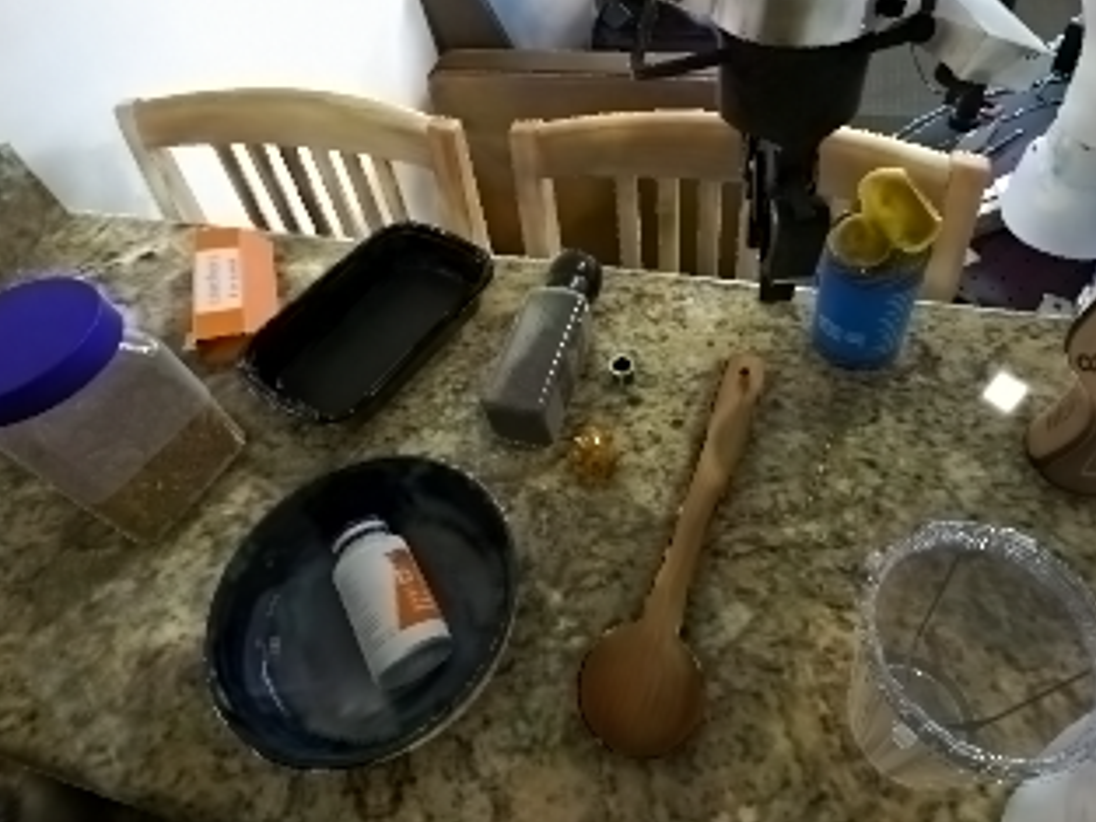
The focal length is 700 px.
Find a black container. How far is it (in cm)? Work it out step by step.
Location: (316, 369)
Edges: (280, 408), (455, 234)
Apparent size = √((455 - 280)² + (408 - 234)²) = 247 px
True size ≈ 22.4 cm
Distance from the camera = focal length · true size / apparent size = 700 · 22.4 / 247 = 63.5 cm
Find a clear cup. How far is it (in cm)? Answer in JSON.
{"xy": [950, 711], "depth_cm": 40.9}
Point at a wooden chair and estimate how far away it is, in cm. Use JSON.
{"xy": [365, 127], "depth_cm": 80.9}
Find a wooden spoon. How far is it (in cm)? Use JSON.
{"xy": [653, 669], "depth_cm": 43.4}
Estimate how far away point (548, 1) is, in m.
1.754
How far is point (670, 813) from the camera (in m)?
0.393
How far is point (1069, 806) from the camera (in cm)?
28.5
